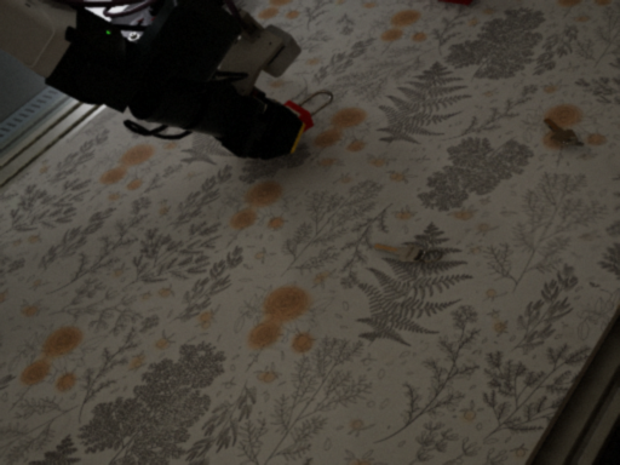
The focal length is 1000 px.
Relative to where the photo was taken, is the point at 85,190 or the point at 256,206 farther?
the point at 85,190

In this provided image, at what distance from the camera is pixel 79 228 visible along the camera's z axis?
1091 millimetres

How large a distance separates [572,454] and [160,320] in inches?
15.73

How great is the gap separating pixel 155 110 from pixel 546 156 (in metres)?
0.395

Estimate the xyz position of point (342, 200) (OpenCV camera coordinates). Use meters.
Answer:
(0.033, -0.033, 1.030)

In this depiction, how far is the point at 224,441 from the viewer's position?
82.5cm

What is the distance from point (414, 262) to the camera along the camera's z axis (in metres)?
0.933

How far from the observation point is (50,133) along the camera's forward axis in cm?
125.4

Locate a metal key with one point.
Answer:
[411,254]

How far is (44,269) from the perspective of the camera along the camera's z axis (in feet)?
3.443

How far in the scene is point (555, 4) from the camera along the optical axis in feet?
4.036

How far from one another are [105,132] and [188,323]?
1.250ft

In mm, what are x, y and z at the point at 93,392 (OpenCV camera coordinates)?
(-195, 145, 899)

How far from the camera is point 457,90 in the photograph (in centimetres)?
113.6

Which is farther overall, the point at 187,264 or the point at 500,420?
the point at 187,264

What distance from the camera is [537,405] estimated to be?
2.579 feet

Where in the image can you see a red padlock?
(297, 108)

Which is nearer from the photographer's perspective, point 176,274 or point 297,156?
point 176,274

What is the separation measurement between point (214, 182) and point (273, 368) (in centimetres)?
29.6
